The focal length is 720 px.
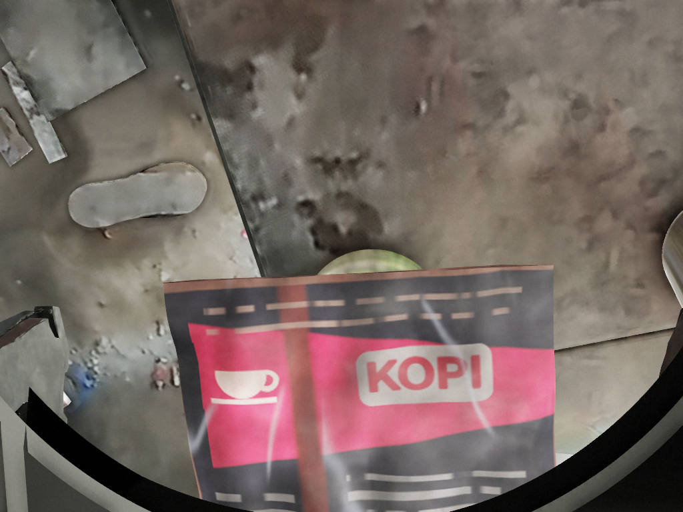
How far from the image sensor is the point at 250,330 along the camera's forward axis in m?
0.160

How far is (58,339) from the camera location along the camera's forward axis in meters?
0.105

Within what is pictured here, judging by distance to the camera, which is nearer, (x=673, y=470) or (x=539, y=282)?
(x=673, y=470)

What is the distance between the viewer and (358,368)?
0.160 meters

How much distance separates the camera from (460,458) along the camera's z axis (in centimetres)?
16.8

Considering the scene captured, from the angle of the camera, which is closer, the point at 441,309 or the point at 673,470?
the point at 673,470

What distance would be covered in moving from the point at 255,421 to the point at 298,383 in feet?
0.046

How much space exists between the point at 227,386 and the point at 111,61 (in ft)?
4.180

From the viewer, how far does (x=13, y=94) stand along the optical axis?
4.566 feet

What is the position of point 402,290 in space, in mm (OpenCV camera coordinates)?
(13, 7, 156)

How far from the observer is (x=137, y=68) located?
1.315 m

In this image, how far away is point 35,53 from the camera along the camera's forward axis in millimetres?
1320

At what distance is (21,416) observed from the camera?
0.319 feet

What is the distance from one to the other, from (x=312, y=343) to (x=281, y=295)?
0.51 inches

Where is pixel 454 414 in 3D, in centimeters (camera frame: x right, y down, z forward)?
(2.6, 3.6, 16.4)

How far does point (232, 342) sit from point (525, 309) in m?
0.065

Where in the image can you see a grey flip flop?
(166, 185)

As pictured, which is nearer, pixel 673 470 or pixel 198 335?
pixel 673 470
